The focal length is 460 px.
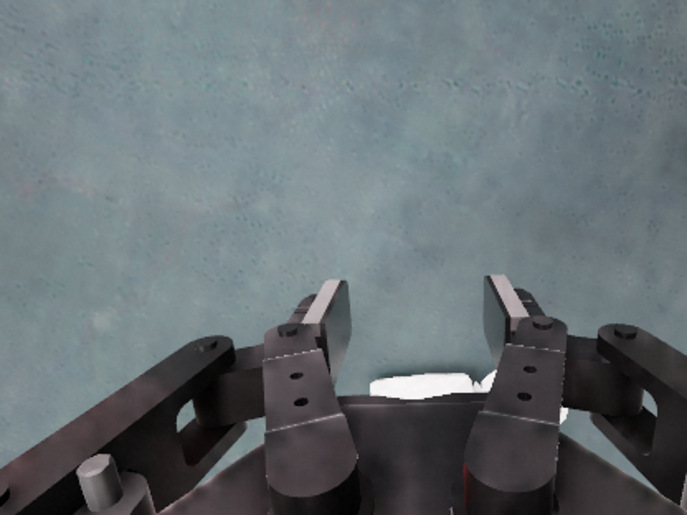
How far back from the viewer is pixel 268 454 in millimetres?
65

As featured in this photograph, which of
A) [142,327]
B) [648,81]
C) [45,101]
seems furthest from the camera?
[142,327]

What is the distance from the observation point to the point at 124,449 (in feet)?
0.287

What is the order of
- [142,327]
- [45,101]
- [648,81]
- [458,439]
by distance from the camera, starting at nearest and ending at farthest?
[458,439] → [648,81] → [45,101] → [142,327]

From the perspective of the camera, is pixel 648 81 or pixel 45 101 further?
pixel 45 101

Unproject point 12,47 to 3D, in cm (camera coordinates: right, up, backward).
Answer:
(-13.1, 8.5, -20.9)

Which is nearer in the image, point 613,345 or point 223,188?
point 613,345

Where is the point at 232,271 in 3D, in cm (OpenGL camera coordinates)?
(-5.0, -0.7, -22.3)

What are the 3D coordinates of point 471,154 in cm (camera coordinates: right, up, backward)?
(5.7, 4.5, -19.5)

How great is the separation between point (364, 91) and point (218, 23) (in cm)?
6.3

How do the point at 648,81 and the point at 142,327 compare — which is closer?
the point at 648,81

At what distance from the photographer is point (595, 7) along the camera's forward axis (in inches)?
6.82

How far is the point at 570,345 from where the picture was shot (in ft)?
0.347

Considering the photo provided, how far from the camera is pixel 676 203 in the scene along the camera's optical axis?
18.7 centimetres

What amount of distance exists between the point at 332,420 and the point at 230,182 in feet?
0.525

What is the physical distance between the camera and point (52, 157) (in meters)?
0.219

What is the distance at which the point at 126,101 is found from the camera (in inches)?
8.22

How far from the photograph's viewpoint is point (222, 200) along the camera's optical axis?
215 mm

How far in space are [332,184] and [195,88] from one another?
68 mm

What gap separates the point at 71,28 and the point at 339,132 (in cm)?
11.2

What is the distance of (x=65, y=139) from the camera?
21.7 cm

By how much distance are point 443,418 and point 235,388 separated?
5.5cm

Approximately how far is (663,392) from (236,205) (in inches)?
7.07
